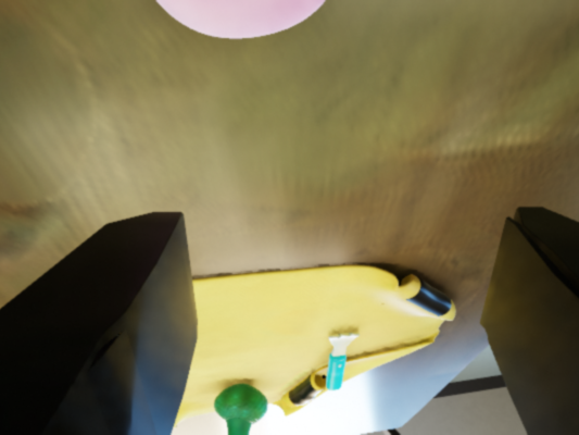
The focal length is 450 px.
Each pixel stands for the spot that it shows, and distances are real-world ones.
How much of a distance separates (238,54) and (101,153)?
0.063 meters

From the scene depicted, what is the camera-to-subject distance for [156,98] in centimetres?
14.5

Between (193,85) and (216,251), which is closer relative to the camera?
(193,85)

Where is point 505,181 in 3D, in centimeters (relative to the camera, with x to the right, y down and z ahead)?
(10.2, -1.7, 20.7)

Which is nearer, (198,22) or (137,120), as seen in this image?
(198,22)

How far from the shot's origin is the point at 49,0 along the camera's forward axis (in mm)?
116

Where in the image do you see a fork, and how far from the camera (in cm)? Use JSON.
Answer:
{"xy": [337, 361], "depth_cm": 35.8}

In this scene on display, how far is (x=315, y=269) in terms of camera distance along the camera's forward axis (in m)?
0.249

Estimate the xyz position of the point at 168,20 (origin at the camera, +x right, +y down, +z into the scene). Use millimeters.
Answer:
(-33, -54, 124)

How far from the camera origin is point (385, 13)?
130 mm

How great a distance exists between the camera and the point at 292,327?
0.314m

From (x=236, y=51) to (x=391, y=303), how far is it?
211 mm

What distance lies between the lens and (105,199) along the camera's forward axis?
0.596 feet

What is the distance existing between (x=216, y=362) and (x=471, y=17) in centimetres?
29.9

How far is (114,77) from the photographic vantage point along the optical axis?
0.137 metres

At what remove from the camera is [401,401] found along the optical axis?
0.587m

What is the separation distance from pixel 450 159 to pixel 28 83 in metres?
0.156

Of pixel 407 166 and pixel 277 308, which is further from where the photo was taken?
pixel 277 308
